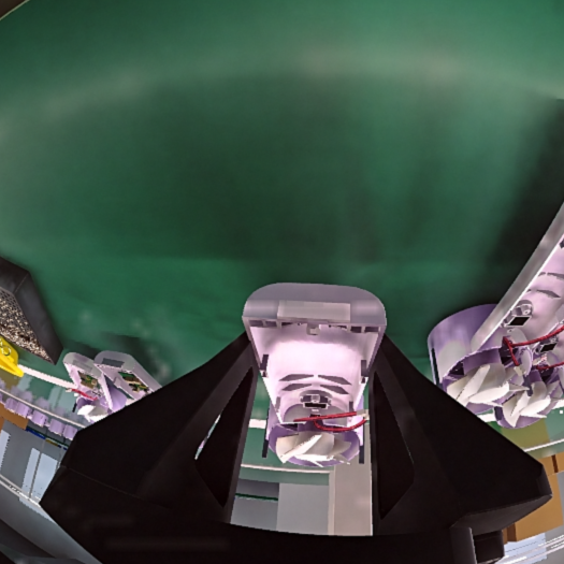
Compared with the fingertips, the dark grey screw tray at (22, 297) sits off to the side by 0.217 m left.
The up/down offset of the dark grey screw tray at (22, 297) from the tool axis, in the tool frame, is 0.021 m down.
